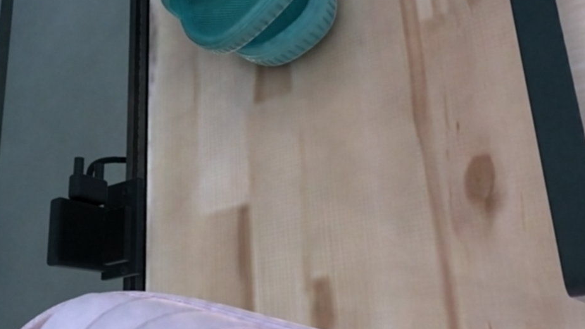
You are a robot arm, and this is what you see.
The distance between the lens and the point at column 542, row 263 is 31cm.
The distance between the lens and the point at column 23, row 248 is 188cm.
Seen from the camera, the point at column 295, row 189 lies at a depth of 40cm.
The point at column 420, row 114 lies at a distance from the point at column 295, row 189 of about 9cm.
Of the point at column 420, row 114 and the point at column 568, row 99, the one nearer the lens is the point at column 568, row 99.
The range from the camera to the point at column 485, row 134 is 34cm.
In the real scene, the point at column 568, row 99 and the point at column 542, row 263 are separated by 19cm, point to point.
